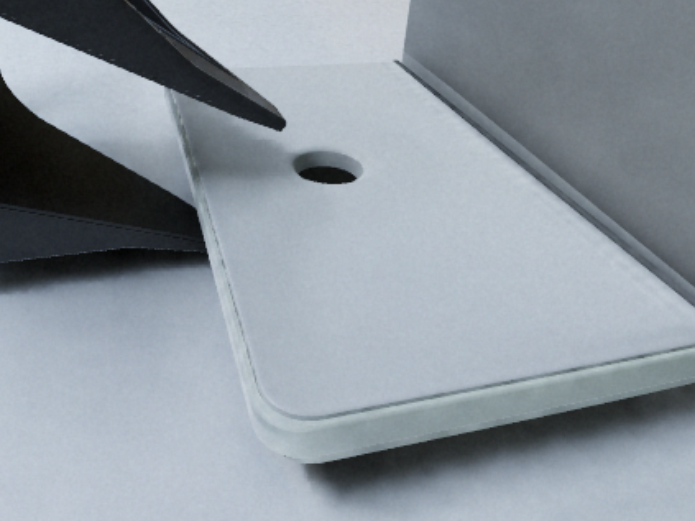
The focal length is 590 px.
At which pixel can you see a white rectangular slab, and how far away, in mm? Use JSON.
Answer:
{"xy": [321, 248], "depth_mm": 138}

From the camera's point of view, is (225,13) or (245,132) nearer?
(245,132)

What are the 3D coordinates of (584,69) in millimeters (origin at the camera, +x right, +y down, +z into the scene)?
(62, -50, 161)

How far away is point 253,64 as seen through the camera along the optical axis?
31.4 cm

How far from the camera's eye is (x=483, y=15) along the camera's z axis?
20.0 centimetres

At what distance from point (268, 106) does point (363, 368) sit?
8.2 centimetres

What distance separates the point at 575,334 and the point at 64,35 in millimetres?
123

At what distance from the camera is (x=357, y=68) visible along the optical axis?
24.8 centimetres

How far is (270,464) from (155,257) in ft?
0.260

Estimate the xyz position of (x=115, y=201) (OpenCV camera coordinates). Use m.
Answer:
(-0.065, -0.017, 0.163)

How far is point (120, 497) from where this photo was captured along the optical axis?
111mm

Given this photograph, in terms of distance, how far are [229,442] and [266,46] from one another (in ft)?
0.887

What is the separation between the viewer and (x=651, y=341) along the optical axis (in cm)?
12.2

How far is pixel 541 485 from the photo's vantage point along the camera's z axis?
12.3 cm

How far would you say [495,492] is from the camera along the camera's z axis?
120 millimetres

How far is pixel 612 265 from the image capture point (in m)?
0.144

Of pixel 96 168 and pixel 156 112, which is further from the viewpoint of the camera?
pixel 156 112

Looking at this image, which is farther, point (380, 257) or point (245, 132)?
point (245, 132)
